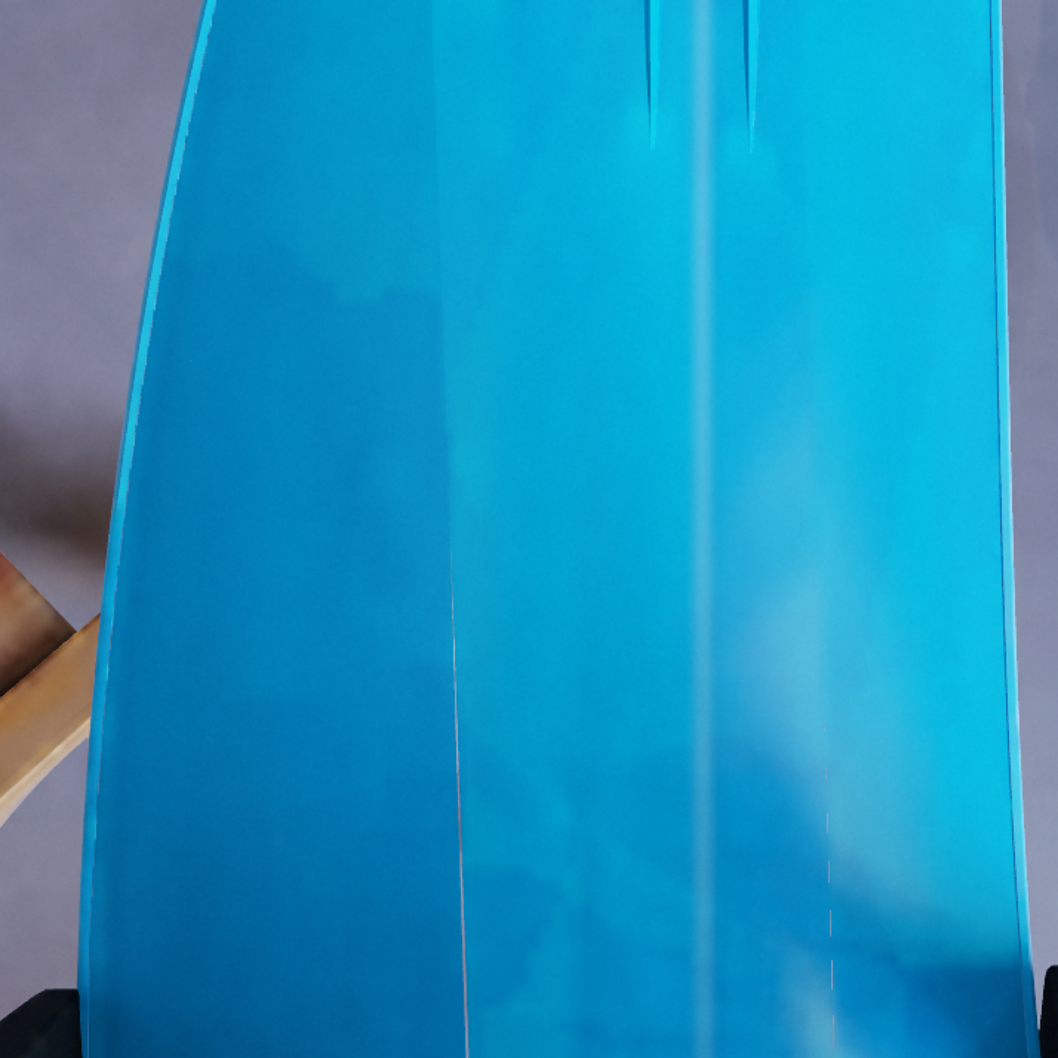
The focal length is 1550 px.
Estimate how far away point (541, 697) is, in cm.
9.0
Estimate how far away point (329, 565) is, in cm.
9.2
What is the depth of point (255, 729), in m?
0.094
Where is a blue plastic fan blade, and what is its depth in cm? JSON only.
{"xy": [402, 215], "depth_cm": 9.1}
